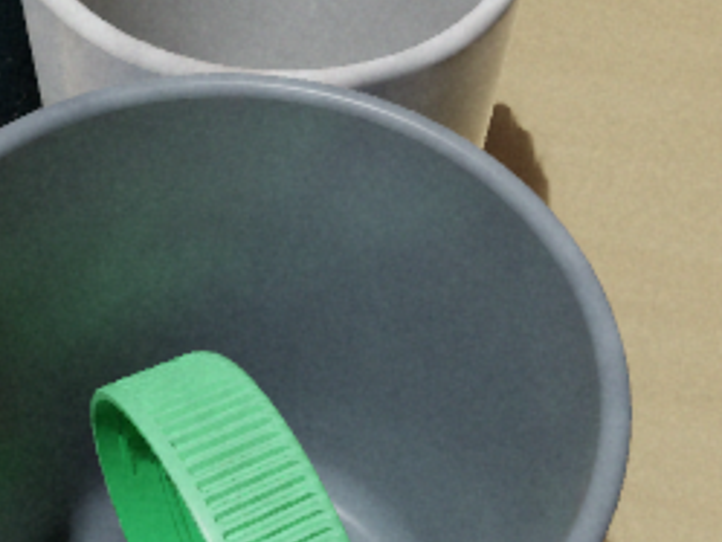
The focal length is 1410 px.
### I want the one farther from the camera, point (x=24, y=453) or point (x=279, y=50).
point (x=279, y=50)

### Let me know the depth of point (x=201, y=288). Round it.
about 20 cm

### How far is point (x=561, y=534) from me, looking through this camera? Round it.
about 15 cm

### Say how far point (x=181, y=102) is from point (x=24, y=453). Round it.
about 6 cm

